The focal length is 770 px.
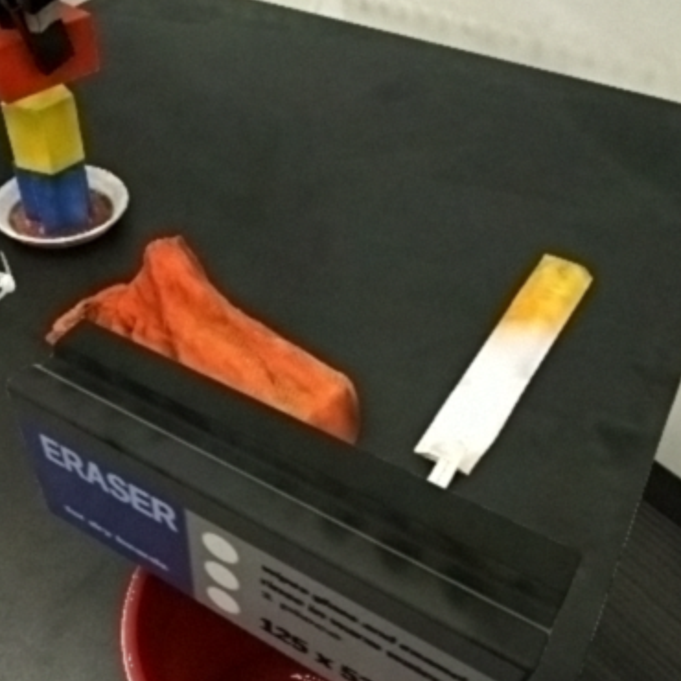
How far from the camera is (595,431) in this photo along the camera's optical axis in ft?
1.310

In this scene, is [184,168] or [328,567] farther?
[184,168]

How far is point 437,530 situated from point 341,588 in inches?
0.86

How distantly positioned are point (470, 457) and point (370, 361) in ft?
0.258

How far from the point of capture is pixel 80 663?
0.933 feet

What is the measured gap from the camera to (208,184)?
0.537m

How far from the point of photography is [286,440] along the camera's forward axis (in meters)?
0.166

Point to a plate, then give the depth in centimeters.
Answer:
[2, 216], 47.6 centimeters

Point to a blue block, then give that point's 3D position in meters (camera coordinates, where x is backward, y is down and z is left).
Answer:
[50, 196], at (-0.459, -0.087, 0.175)

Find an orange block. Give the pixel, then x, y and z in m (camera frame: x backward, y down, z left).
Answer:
[2,63], at (-0.383, -0.139, 0.170)

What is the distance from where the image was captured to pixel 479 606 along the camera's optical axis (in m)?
0.142

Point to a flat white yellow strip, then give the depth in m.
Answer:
(481, 392), 0.404 m

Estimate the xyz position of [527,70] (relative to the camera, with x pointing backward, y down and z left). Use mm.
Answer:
(-695, -225, -154)

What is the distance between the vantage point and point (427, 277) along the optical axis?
48.0 centimetres

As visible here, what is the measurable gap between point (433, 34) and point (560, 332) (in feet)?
3.302

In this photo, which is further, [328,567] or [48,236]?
[48,236]

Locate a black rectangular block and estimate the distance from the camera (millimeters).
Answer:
(223, 477), 157 millimeters

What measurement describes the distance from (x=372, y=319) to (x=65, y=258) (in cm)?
19.2

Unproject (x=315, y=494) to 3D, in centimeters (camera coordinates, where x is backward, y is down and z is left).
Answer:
(-16.1, 3.2, 0.5)

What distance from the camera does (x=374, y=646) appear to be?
15.7 centimetres

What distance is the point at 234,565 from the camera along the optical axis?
167mm

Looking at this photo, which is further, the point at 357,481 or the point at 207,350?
the point at 207,350
